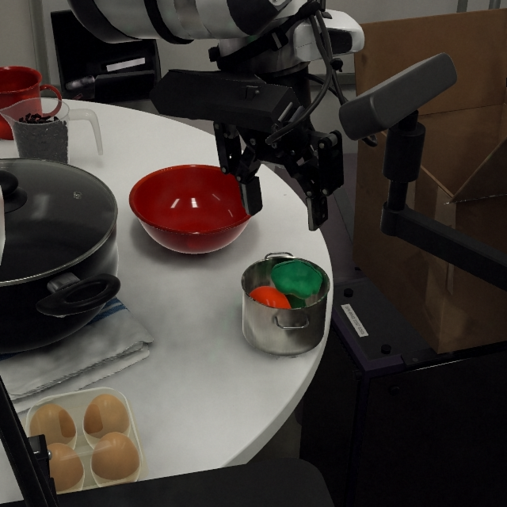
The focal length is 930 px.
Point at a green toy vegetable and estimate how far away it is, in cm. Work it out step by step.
Position in the image: (287, 279)
Endpoints: (283, 262), (310, 295)
Apparent size = sqrt((310 - 283)^2 + (295 - 262)^2) = 43 px
True size ≈ 4.7 cm
Depth = focal length * true size / apparent size = 930 * 4.7 / 43 = 101.7 cm
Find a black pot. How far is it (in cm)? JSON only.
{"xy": [30, 302], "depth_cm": 91.0}
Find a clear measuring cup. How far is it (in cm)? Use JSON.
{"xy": [43, 135], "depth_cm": 122.1}
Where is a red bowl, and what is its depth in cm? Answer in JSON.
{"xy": [166, 208], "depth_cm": 118.3}
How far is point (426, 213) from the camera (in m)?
1.246
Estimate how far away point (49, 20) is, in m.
1.790
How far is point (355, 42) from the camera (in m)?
0.826
